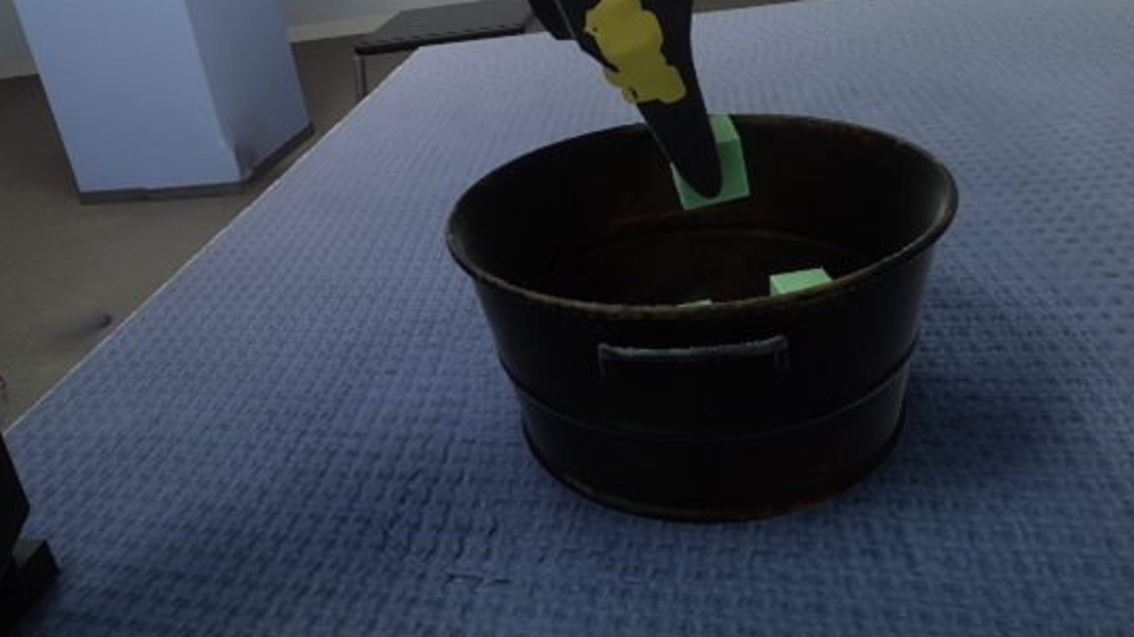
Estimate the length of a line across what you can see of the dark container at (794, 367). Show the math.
Real size ≈ 13.7 cm
Edge pixels: (486, 319), (921, 319)
Size in pixels = 921 - 486 = 435 px
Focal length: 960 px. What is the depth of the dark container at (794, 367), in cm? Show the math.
Distance from the camera = focal length · real size / size in pixels = 960 · 13.7 / 435 = 30.2 cm
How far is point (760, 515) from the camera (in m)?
0.30
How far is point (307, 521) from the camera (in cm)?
34.2
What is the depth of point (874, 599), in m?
0.27
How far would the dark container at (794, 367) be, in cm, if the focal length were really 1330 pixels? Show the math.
Distance from the camera = focal length · real size / size in pixels = 1330 · 13.7 / 435 = 41.9 cm
